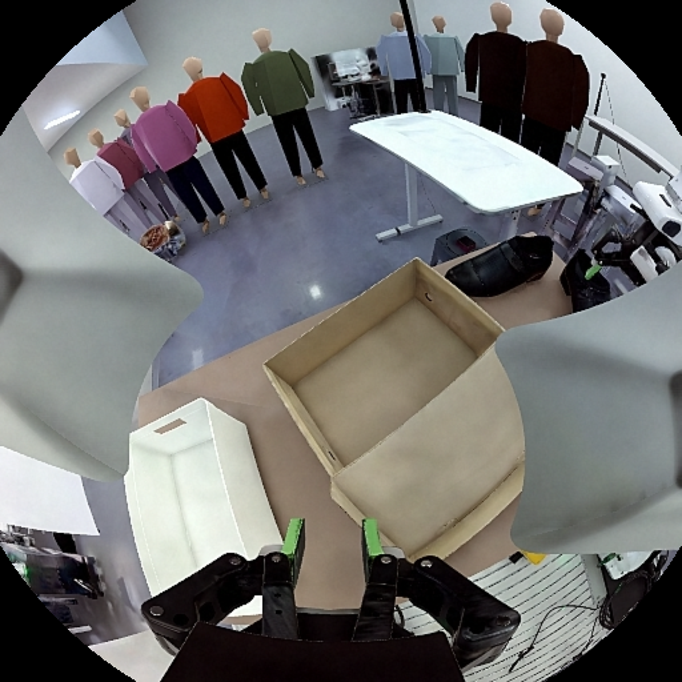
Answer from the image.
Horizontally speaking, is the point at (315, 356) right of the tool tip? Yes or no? No
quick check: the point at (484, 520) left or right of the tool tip My answer: right.
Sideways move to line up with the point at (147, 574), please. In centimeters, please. For the point at (147, 574): 32.0 cm to the left.
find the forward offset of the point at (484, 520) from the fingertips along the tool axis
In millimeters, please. About 185 mm, forward only.
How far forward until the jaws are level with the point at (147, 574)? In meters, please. 0.137 m in the pointing direction.
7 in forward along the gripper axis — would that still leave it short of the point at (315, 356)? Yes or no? Yes
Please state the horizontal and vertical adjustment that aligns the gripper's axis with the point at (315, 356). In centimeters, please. Aligning the claw with the point at (315, 356) in the gripper's own frame takes 4.3 cm to the left and 12.2 cm up.
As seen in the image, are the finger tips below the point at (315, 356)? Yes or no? Yes.
